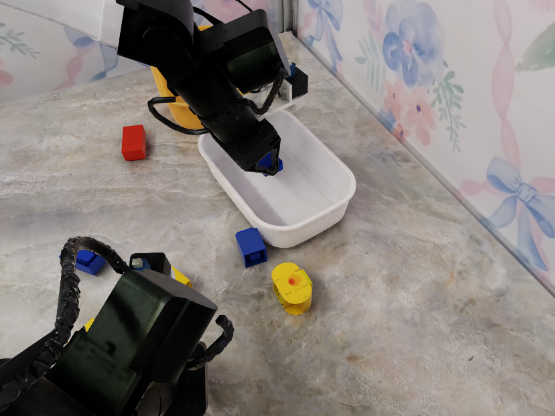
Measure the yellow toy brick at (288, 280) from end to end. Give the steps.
Physical span ≈ 7.0 cm
Endpoints: (279, 264), (306, 310)
Span in pixels = √((306 − 279)² + (310 − 264)²) = 53 px
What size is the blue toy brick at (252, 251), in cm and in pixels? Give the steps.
Physical span ≈ 5.1 cm
Endpoints: (245, 229), (257, 264)
Span in pixels = √((257 − 245)² + (264 − 229)²) = 37 px
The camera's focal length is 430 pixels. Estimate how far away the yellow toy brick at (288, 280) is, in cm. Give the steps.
Depth = focal length × physical span ÷ span in pixels = 430 × 7.0 ÷ 53 = 56.8 cm
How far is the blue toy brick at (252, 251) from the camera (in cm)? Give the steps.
Depth = focal length × physical span ÷ span in pixels = 430 × 5.1 ÷ 37 = 59.3 cm
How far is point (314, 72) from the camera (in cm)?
88.6
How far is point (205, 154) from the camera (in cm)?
63.1
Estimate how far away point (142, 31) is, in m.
0.408
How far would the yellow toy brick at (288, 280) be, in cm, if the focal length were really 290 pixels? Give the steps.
Depth = focal length × physical span ÷ span in pixels = 290 × 7.0 ÷ 53 = 38.3 cm
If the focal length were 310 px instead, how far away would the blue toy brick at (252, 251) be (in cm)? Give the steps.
Depth = focal length × physical span ÷ span in pixels = 310 × 5.1 ÷ 37 = 42.7 cm
